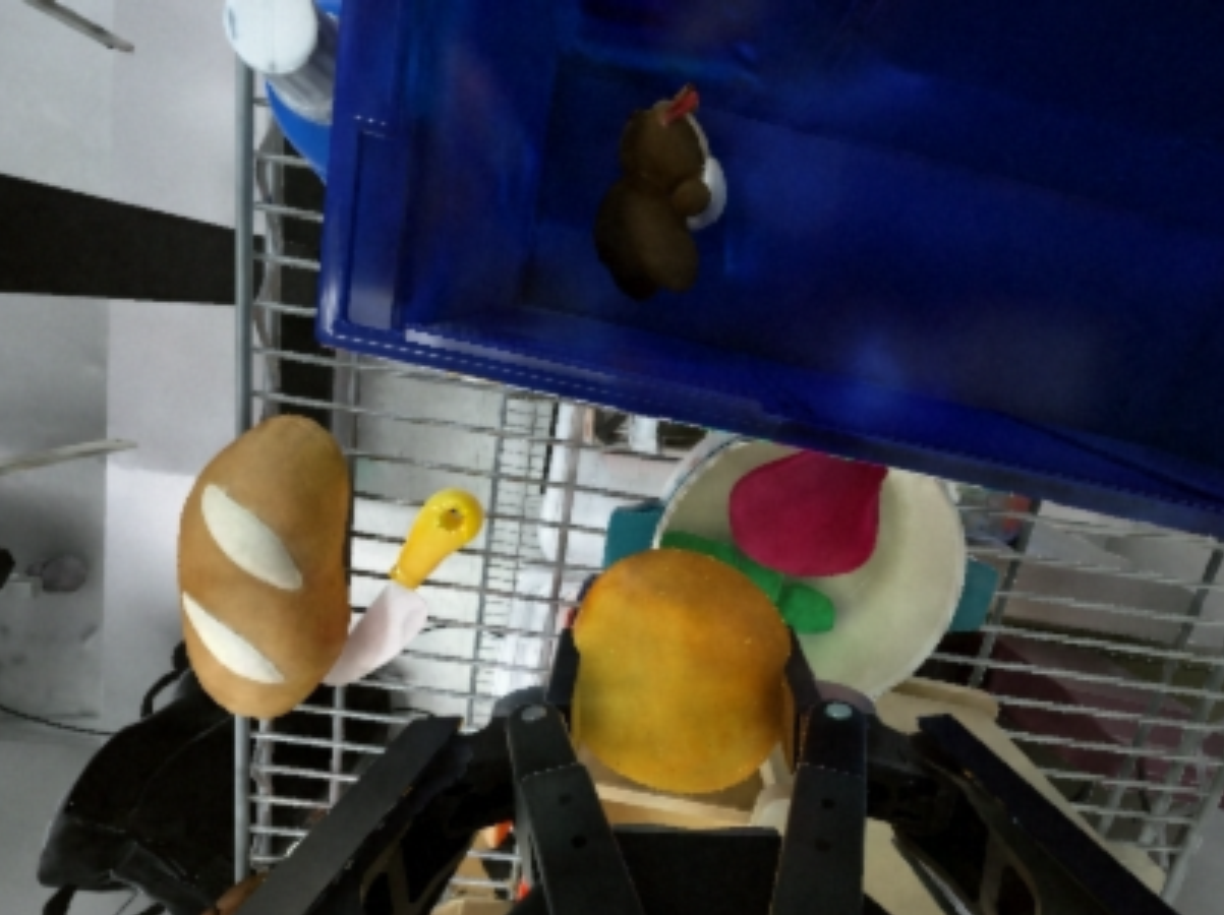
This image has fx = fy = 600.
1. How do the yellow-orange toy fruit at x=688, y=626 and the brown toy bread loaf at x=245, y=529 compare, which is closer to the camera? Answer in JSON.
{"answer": "yellow-orange toy fruit"}
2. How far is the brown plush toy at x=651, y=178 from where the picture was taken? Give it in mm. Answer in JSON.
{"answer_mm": 224}
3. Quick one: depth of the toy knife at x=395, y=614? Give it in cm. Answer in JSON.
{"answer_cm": 29.4}
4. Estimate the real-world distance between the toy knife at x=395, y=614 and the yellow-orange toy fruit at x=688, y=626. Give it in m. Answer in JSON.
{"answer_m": 0.202}
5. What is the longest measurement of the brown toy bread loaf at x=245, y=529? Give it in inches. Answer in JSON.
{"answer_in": 5.3}
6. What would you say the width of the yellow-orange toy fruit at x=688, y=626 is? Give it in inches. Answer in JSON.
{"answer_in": 2.0}
